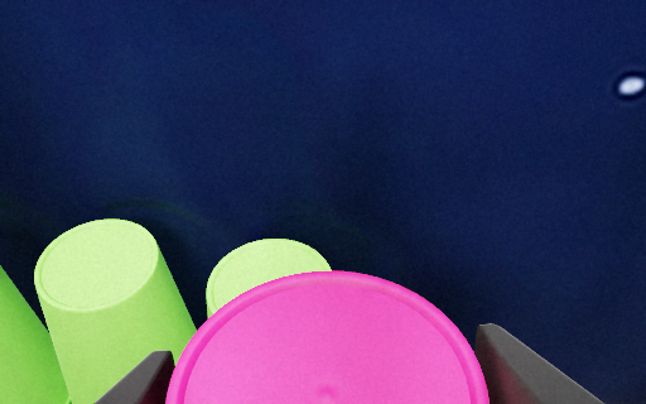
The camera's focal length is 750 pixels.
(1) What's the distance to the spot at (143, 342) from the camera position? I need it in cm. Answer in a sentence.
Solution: The depth of the spot at (143, 342) is 25.6 cm.
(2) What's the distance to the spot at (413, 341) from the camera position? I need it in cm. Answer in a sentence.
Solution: The depth of the spot at (413, 341) is 10.3 cm.
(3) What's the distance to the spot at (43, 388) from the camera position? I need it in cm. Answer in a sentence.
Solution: The depth of the spot at (43, 388) is 29.4 cm.
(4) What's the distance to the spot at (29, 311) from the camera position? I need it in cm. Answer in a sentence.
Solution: The depth of the spot at (29, 311) is 29.0 cm.
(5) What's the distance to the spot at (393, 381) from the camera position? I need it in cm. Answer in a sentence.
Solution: The depth of the spot at (393, 381) is 9.9 cm.
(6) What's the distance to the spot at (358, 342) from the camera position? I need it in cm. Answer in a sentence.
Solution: The depth of the spot at (358, 342) is 10.3 cm.
